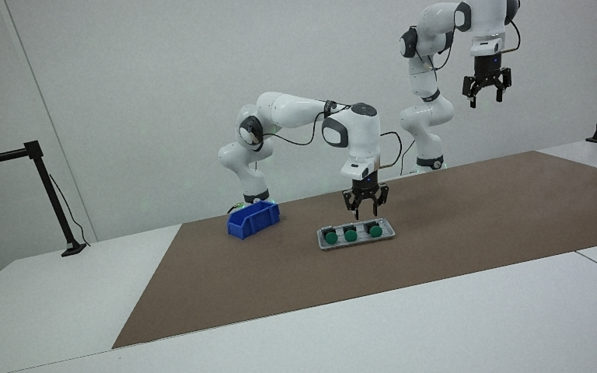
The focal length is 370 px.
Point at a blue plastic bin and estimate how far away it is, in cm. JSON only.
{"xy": [249, 217], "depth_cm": 133.8}
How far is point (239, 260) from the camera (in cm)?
118.4
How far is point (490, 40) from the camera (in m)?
1.075
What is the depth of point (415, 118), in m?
1.653
